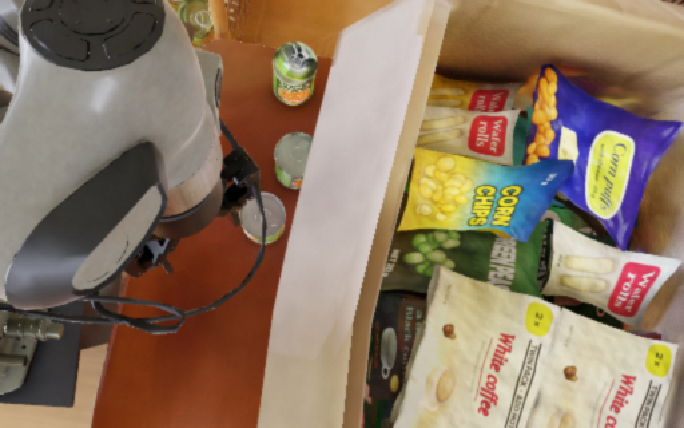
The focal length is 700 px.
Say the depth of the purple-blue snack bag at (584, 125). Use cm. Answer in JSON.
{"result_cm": 63.0}

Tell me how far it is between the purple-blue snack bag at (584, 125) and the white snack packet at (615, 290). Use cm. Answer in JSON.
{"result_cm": 16.0}

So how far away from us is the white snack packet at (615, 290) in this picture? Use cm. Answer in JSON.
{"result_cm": 66.0}

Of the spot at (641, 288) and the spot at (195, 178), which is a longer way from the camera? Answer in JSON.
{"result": "spot at (641, 288)"}

